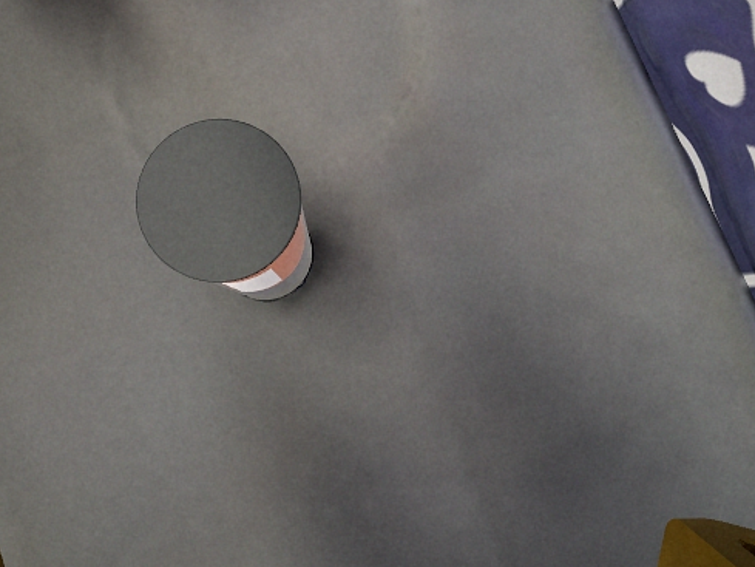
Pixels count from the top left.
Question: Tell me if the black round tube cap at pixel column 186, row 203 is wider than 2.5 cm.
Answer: Yes

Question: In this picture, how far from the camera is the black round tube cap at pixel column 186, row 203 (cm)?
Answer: 17.4 cm

